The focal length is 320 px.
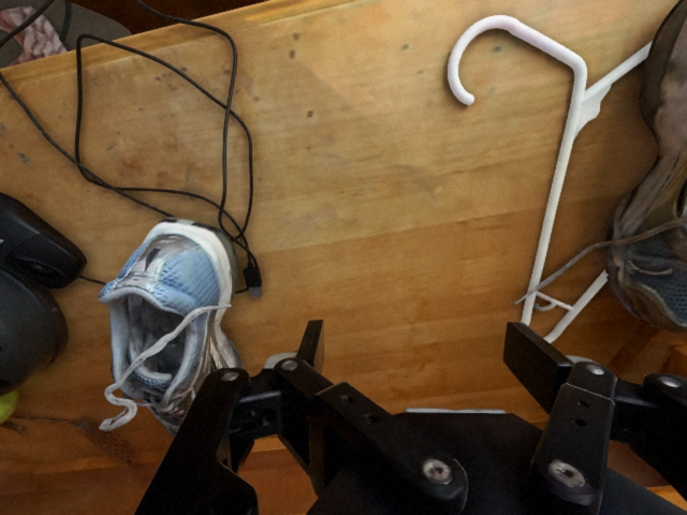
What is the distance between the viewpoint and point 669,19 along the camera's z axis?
213 millimetres

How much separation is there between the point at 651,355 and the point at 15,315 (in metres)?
0.644

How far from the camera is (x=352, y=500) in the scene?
65 millimetres

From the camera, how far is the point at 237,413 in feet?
0.324

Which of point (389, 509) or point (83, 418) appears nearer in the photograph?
point (389, 509)

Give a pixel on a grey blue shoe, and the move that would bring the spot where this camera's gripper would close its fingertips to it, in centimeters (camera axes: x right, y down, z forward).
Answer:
[166, 364], offset (-23.3, 8.4, 19.3)

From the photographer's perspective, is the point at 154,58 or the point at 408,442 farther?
the point at 154,58

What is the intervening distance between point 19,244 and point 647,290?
1.797 feet

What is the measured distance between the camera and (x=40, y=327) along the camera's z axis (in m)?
0.330

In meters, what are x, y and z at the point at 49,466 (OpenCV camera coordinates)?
(-0.427, 0.304, 0.463)

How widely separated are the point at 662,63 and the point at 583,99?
0.046 meters

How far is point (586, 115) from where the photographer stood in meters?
0.250

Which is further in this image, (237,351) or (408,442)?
(237,351)

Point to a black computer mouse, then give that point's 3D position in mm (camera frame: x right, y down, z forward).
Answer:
(25, 241), at (-287, -14, 287)

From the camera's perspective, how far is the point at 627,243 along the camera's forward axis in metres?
0.263

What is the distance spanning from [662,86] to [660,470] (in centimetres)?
25.8

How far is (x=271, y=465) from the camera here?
1.417ft

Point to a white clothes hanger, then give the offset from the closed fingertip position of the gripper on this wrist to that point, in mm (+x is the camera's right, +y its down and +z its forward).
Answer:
[588, 106], offset (157, -154, 81)

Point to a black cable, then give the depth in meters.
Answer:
(253, 276), 0.316 meters

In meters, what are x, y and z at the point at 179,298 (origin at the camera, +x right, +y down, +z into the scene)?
(-0.117, 0.030, 0.227)

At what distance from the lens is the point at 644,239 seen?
257 millimetres
